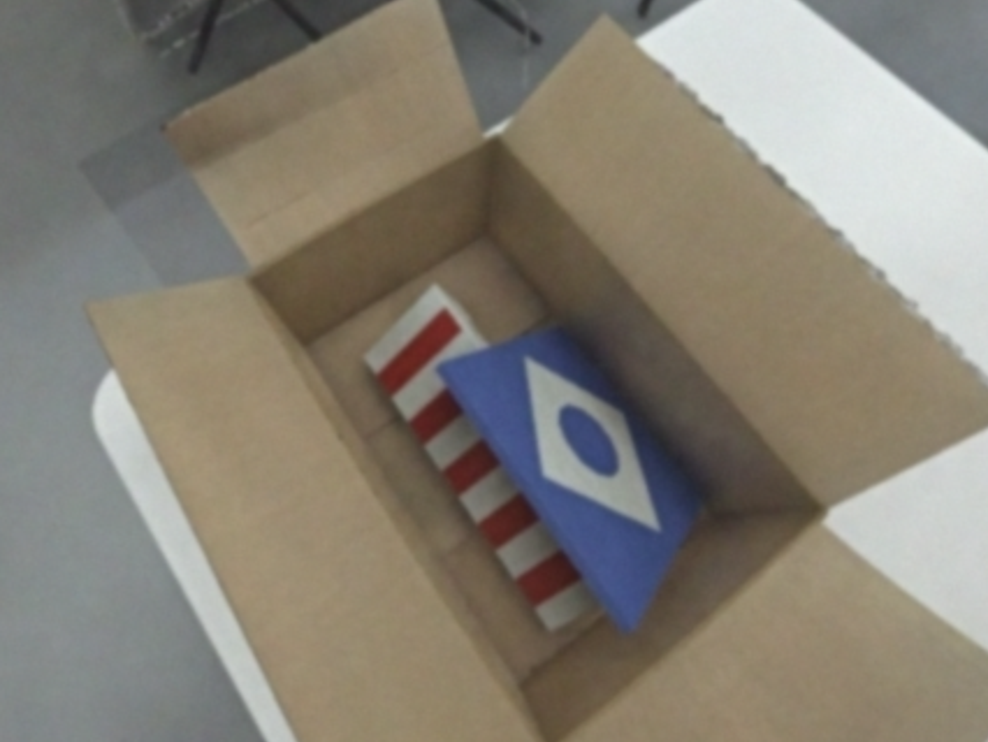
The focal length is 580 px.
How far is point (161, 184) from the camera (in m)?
1.318
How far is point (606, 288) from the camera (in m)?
0.278
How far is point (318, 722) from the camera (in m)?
0.169
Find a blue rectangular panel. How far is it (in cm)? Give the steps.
Position in the image: (587, 502)
Edges: (503, 343), (665, 570)
Span in the image = √((665 - 503)² + (570 - 343)²) = 279 px
Actual span ≈ 12.5 cm
Distance = focal length · actual span / span in the image = 580 · 12.5 / 279 = 26.0 cm
